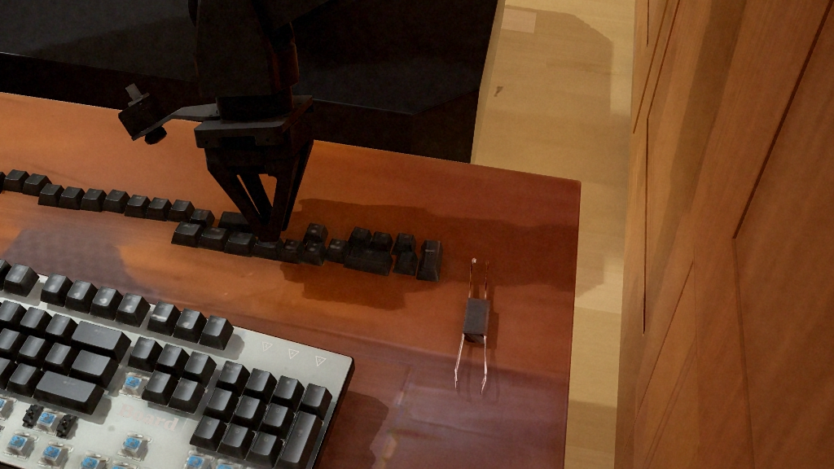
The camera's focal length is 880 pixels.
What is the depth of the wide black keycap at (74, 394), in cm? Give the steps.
Physical size ≈ 4.1 cm
Edge pixels: (37, 383), (99, 401)
Size in the image = √((99 - 37)² + (401 - 383)²) = 65 px
Depth = focal length · physical size / size in the image = 880 · 4.1 / 65 = 55.5 cm
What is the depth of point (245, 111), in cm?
64.0
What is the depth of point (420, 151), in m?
0.948
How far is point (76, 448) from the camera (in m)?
0.562
